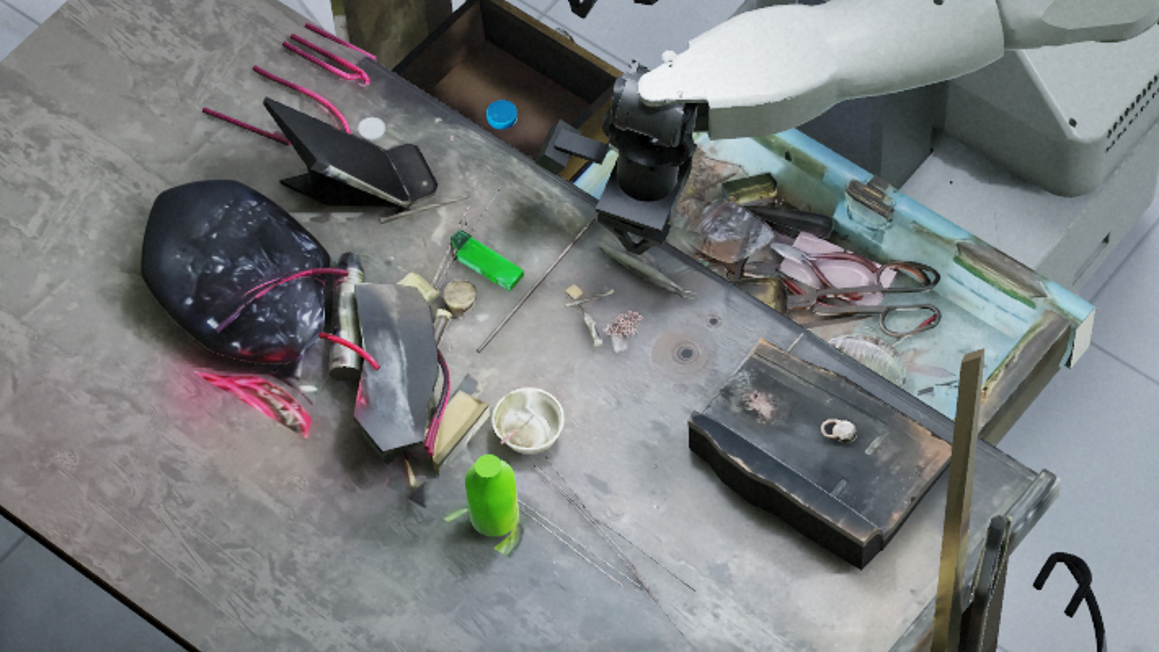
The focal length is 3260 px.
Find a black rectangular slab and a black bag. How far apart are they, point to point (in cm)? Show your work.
Black rectangular slab: at (769, 476), depth ≈ 298.3 cm
Black bag: at (227, 226), depth ≈ 317.5 cm
Gap in the image plane ≈ 56.8 cm
Depth gap = 317.5 − 298.3 = 19.2 cm
Straight-line distance = √(gap in the image plane² + depth gap²) = √(56.8² + 19.2²) = 60.0 cm
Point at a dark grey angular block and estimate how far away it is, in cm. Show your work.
Pixel: (387, 399)
Edges: (361, 374), (439, 374)
Size in the image = 439 − 361 = 78 px
Real size ≈ 7.3 cm
Distance from the camera = focal length × real size ÷ size in the image = 3260 × 7.3 ÷ 78 = 305.1 cm
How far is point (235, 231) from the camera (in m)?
3.173
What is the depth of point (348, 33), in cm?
351.1
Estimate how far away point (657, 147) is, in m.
2.994
